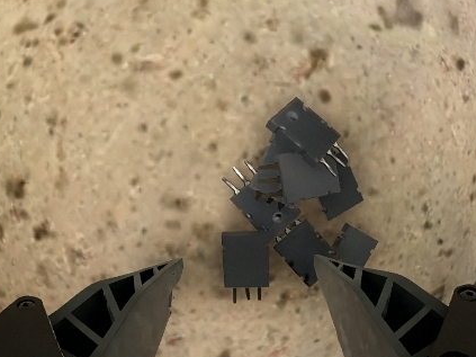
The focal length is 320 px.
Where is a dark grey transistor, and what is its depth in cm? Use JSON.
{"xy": [254, 271], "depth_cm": 13.0}
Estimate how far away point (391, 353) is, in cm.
5.0
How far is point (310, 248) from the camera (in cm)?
13.3
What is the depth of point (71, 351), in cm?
6.2
